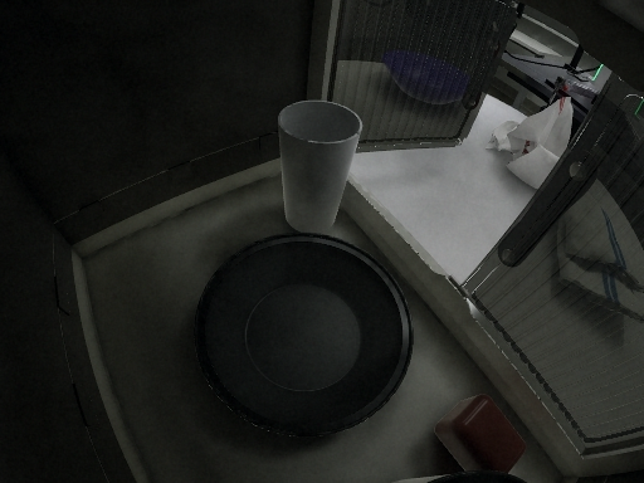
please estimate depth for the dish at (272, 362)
8.7 in, roughly.
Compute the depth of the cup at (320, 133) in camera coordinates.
Looks like 10.6 in.
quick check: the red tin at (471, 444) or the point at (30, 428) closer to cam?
The point at (30, 428), I think.
